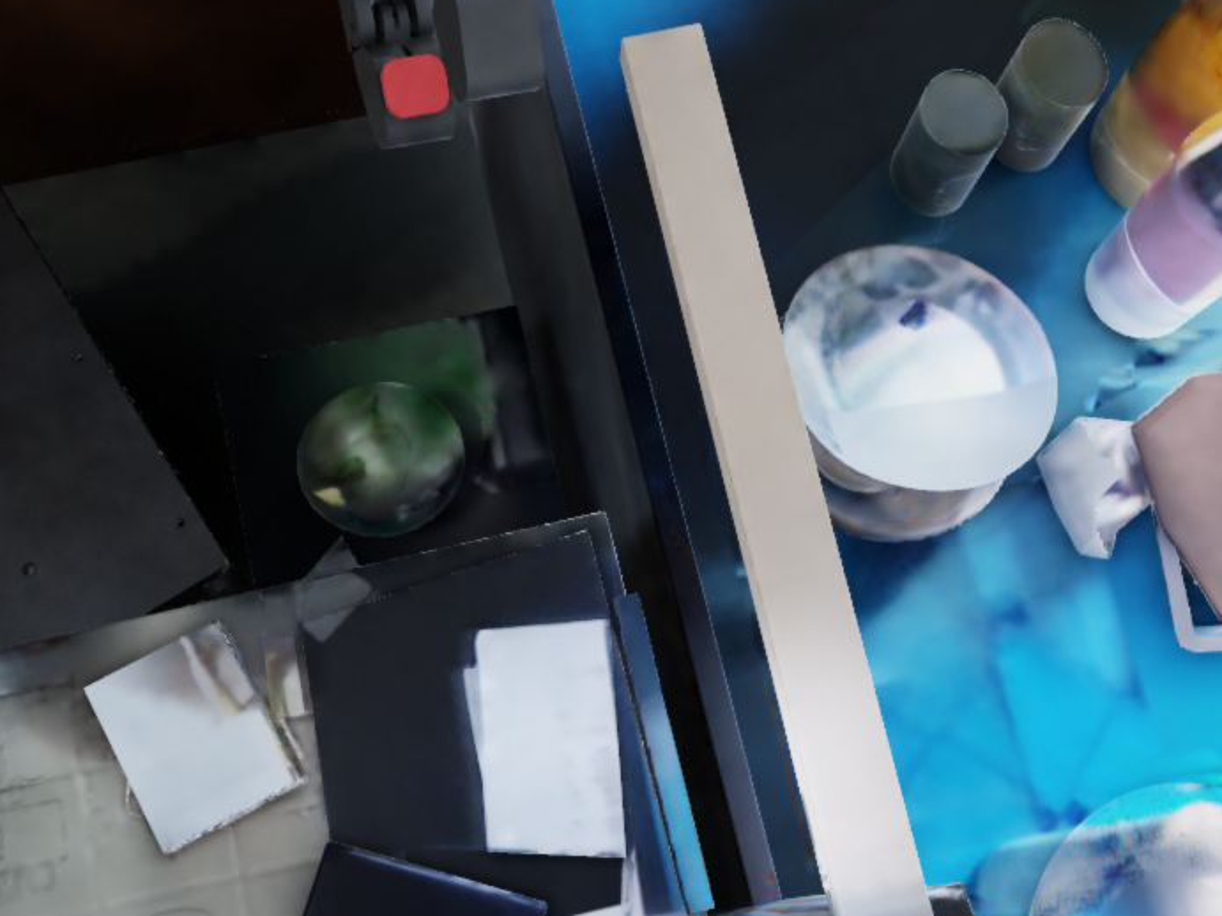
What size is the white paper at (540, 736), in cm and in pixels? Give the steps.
Actual size: about 16.1 cm
Edge pixels: (533, 624), (549, 853)
Apparent size = sqrt((549 - 533)^2 + (853 - 624)^2) = 230 px
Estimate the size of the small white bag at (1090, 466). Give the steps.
Actual size: about 11.7 cm
Edge pixels: (1078, 417), (1112, 554)
Apparent size = sqrt((1112 - 1078)^2 + (554 - 417)^2) = 141 px
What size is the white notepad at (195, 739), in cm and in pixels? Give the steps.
Actual size: about 13.1 cm
Edge pixels: (151, 652), (235, 818)
Apparent size = sqrt((235 - 151)^2 + (818 - 652)^2) = 186 px
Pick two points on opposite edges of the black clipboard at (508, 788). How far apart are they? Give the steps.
Actual size: about 22.8 cm
Edge pixels: (329, 834), (645, 754)
Apparent size = sqrt((645 - 329)^2 + (834 - 754)^2) = 326 px
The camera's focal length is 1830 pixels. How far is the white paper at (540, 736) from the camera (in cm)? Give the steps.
Distance from the camera = focal length * actual size / apparent size = 1830 * 16.1 / 230 = 128.1 cm
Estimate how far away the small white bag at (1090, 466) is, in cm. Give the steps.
Distance from the camera = focal length * actual size / apparent size = 1830 * 11.7 / 141 = 151.9 cm
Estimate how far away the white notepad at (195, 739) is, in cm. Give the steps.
Distance from the camera = focal length * actual size / apparent size = 1830 * 13.1 / 186 = 128.9 cm
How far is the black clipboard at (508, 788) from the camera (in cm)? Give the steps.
Distance from the camera = focal length * actual size / apparent size = 1830 * 22.8 / 326 = 128.0 cm
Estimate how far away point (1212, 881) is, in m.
1.453
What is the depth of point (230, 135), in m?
2.284
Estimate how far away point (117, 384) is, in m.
1.796
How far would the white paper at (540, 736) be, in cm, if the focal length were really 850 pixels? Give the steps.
Distance from the camera = focal length * actual size / apparent size = 850 * 16.1 / 230 = 59.5 cm
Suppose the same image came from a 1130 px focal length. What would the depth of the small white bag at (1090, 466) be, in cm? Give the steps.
Distance from the camera = focal length * actual size / apparent size = 1130 * 11.7 / 141 = 93.8 cm
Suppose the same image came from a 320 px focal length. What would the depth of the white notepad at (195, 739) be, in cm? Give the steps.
Distance from the camera = focal length * actual size / apparent size = 320 * 13.1 / 186 = 22.5 cm
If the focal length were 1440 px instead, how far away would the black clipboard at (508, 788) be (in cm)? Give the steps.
Distance from the camera = focal length * actual size / apparent size = 1440 * 22.8 / 326 = 100.7 cm
